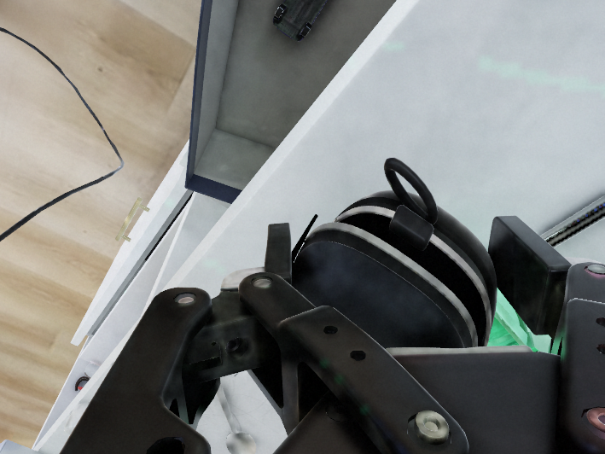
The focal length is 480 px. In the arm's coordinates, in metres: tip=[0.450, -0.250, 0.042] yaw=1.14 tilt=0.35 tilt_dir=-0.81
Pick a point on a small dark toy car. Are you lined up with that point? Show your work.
Small dark toy car: at (285, 18)
Going straight down, the gripper lands at: (384, 219)
Offset right in the image ~ -0.075 m
Offset up in the image ~ -0.030 m, after correcting for the viewing angle (in raw pixels, the point is above the landing spot)
Image right, in the arm's axes = (cos(yaw), sin(yaw)) = (cos(1.14), sin(1.14)) = (0.418, 0.909)
Image up, in the arm's axes = (-sin(yaw), cos(yaw)) = (-0.909, 0.418)
Move = offset right * image right + offset up * image up = -0.075 * (0.418, 0.909) + (-0.030) * (-0.909, 0.418) = (-0.004, -0.081) m
Goal = tip + move = (0.450, -0.250) + (-0.004, -0.081) = (0.446, -0.331) m
Distance to move = sqrt((-0.004)**2 + (-0.081)**2) = 0.081 m
Lined up (within 0.02 m)? 0.081 >= 0.02, so no
